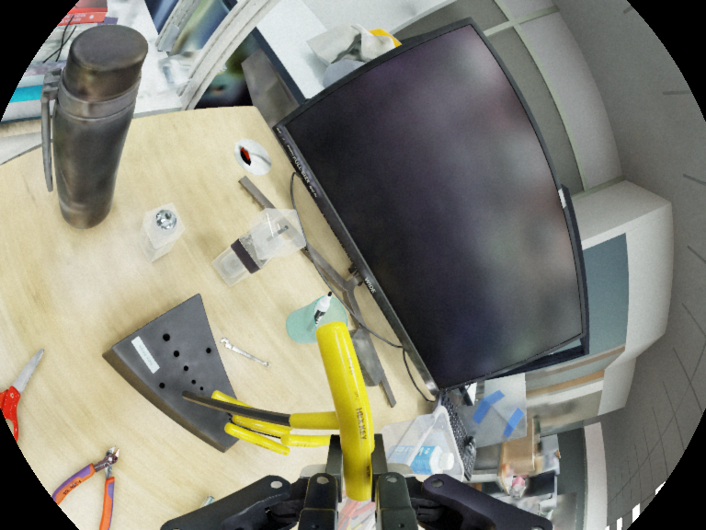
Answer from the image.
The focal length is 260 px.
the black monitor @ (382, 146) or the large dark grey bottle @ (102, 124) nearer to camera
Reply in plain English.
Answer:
The large dark grey bottle is in front.
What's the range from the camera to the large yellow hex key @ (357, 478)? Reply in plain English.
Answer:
Roughly 10.3 cm.
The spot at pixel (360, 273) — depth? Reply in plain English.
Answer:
The spot at pixel (360, 273) sits about 51.9 cm away.
